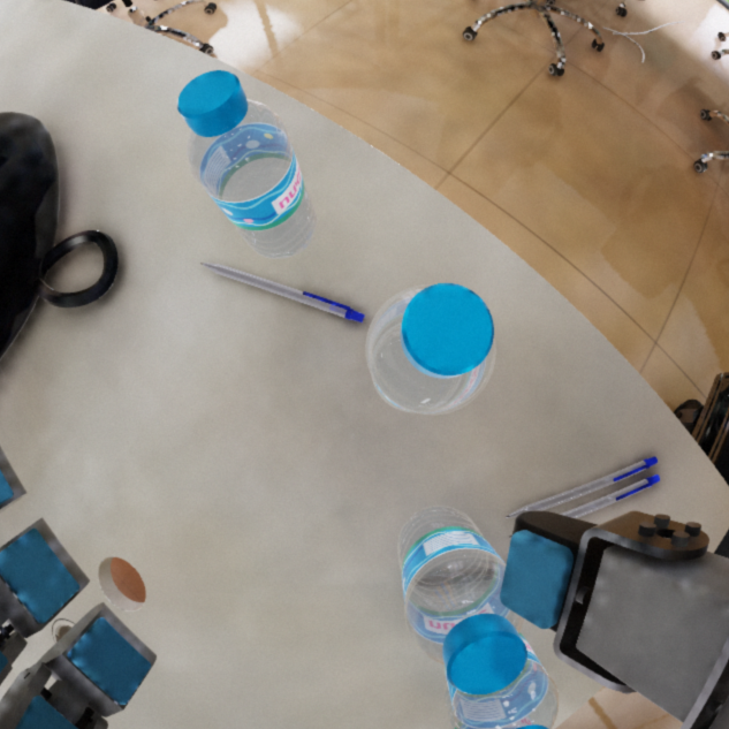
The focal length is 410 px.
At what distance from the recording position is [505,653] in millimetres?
119

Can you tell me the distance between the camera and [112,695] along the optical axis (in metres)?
0.07

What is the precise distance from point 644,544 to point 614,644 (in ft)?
0.08

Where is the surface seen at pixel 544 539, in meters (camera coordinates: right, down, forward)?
(0.042, 0.040, 0.084)

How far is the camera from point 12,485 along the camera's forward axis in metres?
0.08

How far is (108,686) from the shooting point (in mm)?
73

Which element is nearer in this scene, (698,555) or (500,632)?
(698,555)

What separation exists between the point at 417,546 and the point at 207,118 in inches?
9.42

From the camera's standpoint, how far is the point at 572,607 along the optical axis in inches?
2.90

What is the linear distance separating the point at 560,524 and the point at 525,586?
18mm

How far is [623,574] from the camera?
0.06 meters

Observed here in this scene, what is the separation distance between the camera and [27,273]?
10.98 inches

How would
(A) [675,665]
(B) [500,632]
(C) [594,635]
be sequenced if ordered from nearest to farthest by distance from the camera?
1. (A) [675,665]
2. (C) [594,635]
3. (B) [500,632]

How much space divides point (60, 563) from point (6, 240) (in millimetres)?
340

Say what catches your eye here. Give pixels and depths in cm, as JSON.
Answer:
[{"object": "black bag", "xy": [9, 200], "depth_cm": 26.0}]

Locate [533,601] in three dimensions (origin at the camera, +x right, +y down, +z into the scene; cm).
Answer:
(4.0, 5.6, 8.0)

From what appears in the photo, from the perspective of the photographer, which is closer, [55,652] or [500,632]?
[55,652]

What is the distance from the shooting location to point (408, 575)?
0.19 m
